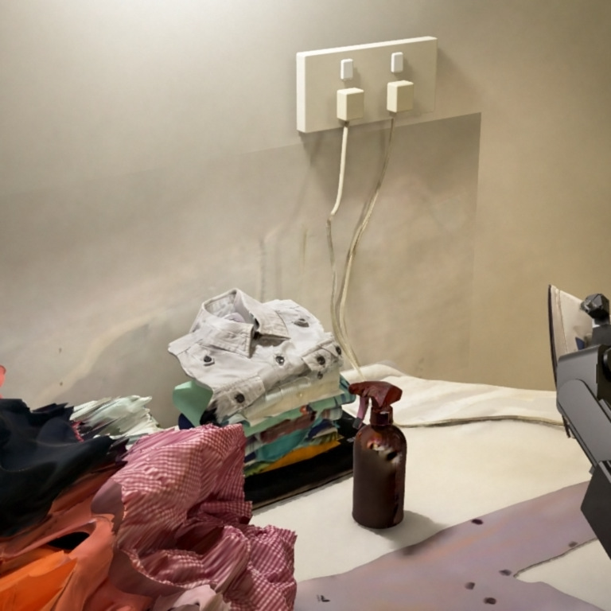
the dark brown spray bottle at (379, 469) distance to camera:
161 cm
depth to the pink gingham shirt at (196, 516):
129 cm
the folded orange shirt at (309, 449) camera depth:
176 cm
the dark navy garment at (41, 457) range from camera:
125 cm
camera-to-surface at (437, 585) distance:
152 cm
